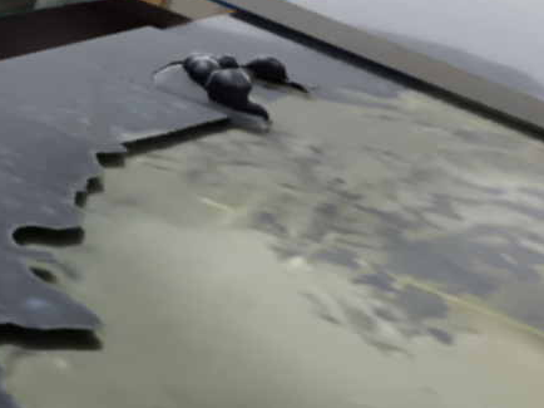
The dark grey lumpy strip at (202, 70) is at a depth of 0.229 m.
From the lens, the surface at (389, 89) is about 0.278 m away.
Comparing how far the surface at (162, 316) and the surface at (382, 55) are from the camera, the farther is the surface at (382, 55).
From the viewpoint of this photo, the surface at (483, 298) is 0.180 m away.
Straight-line distance, the surface at (483, 298) to the dark grey lumpy strip at (202, 70): 0.065 m.
The distance between the lens and the surface at (374, 328) is 0.159 m.
The surface at (466, 211) is at a depth of 0.214 m.
The distance from the camera to the surface at (539, 402) is 0.154 m.
